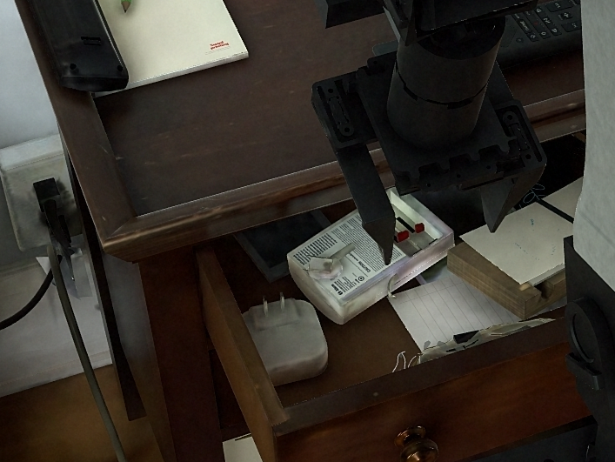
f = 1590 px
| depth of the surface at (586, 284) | 0.738 meters |
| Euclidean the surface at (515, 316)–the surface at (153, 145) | 0.292 meters |
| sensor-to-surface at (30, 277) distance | 1.719 meters |
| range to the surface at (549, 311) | 1.161 meters |
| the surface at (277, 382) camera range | 1.141 meters |
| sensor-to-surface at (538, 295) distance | 1.125 meters |
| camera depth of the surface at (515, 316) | 1.160 meters |
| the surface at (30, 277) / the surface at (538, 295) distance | 0.753 meters |
